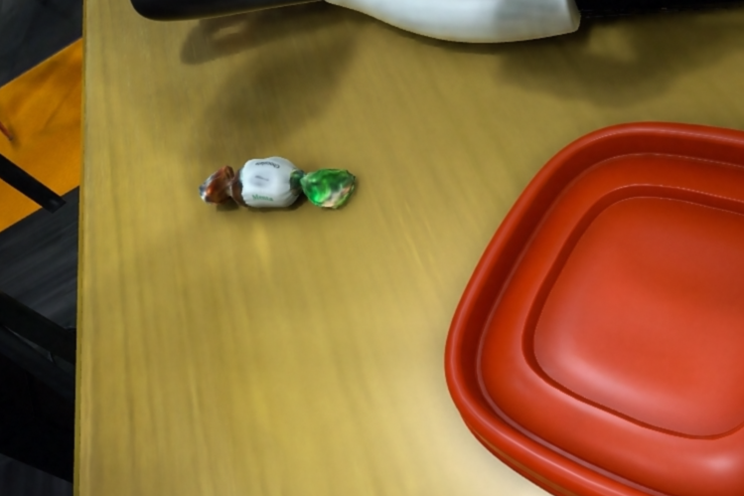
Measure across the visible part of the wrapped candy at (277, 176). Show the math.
True size: about 1.9 cm
Endpoints: (277, 157), (277, 206)
Apparent size = 206 - 157 = 49 px
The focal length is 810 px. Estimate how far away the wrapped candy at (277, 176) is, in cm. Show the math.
Depth = focal length * true size / apparent size = 810 * 1.9 / 49 = 31.4 cm
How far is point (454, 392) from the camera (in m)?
0.219
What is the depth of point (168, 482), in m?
0.260
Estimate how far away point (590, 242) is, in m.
0.237
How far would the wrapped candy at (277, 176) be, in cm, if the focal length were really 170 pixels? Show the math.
Depth = focal length * true size / apparent size = 170 * 1.9 / 49 = 6.6 cm
